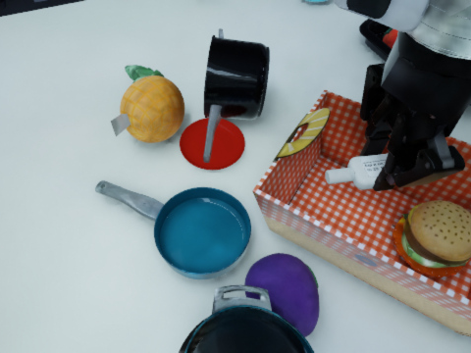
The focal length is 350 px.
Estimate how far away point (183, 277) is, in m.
0.406
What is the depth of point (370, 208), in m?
0.436
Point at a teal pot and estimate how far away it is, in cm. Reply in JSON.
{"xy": [264, 302], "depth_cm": 30.9}
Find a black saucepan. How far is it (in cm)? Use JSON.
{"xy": [249, 68], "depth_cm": 46.4}
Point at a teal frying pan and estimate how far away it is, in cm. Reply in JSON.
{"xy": [191, 219], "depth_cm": 44.7}
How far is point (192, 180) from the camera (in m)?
0.484
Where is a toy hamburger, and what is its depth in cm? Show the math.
Pixel: (449, 234)
Endpoints: (409, 264), (465, 208)
Apparent span = √((465 − 409)² + (264 − 208)²) = 79 px
Actual span ≈ 8.0 cm
Depth = focal length × actual span / apparent span = 350 × 8.0 / 79 = 35.4 cm
